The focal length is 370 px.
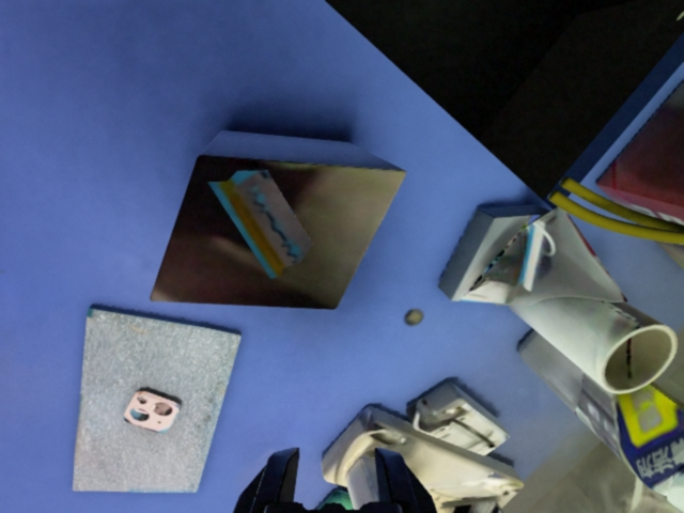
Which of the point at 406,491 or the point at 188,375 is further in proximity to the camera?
the point at 188,375

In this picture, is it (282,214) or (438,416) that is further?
(438,416)

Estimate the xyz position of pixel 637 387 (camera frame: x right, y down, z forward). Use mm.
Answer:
(204, 90, 255)

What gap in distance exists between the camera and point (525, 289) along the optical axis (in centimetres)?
29.7

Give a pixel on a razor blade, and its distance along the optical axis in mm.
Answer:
(262, 207), 147 mm

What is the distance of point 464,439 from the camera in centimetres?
35.3

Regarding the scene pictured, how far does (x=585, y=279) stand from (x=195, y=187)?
0.261m

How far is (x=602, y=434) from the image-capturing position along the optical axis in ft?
0.877

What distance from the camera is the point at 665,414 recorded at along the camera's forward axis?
24.3 centimetres

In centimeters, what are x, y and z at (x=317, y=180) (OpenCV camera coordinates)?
(-1.0, -3.1, 14.8)

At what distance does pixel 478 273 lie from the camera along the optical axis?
0.280 meters

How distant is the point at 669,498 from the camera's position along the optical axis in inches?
9.14

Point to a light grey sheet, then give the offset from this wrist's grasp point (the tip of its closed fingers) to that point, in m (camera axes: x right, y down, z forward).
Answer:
(158,366), offset (-0.135, -0.010, 0.104)

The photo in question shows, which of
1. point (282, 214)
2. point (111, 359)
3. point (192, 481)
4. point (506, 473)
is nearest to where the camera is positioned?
point (282, 214)

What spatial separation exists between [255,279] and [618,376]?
0.878 ft

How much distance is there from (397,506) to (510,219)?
222mm

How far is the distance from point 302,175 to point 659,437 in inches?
11.14

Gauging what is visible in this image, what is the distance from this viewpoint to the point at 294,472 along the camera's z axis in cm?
15.8

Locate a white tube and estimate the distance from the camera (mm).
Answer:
(561,308), 274 mm

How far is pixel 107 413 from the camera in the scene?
28.5cm
